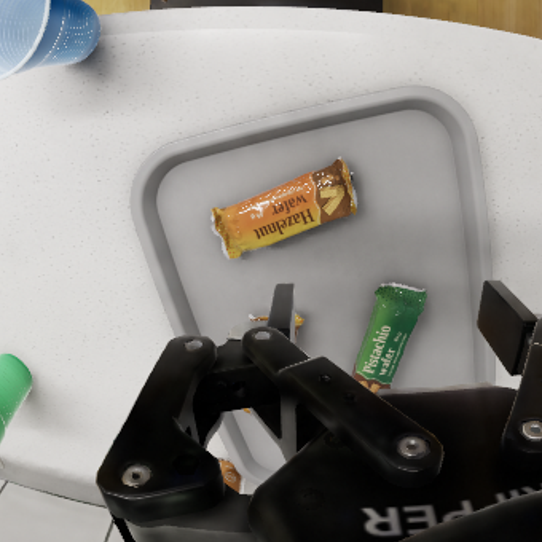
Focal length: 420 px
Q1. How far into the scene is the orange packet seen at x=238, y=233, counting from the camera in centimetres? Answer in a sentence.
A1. The orange packet seen at x=238, y=233 has a depth from the camera of 34.1cm.

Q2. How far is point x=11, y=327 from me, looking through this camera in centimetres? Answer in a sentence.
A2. From where the picture was taken, point x=11, y=327 is about 42.9cm away.

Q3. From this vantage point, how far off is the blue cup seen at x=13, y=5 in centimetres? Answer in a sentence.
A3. The blue cup seen at x=13, y=5 lies at roughly 24.7cm from the camera.

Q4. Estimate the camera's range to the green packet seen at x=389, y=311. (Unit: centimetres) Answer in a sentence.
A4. From where the picture was taken, the green packet seen at x=389, y=311 is about 36.4cm away.

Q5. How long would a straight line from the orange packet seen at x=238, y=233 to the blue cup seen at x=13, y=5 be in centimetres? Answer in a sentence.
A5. The segment joining the orange packet seen at x=238, y=233 and the blue cup seen at x=13, y=5 has a length of 27.1cm.

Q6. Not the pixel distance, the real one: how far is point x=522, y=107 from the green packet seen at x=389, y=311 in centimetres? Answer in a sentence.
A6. The vector from point x=522, y=107 to the green packet seen at x=389, y=311 has a length of 22.4cm.

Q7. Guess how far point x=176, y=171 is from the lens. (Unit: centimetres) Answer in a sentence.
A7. The distance between the lens and point x=176, y=171 is 35.1cm.

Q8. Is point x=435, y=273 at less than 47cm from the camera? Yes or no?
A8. Yes.

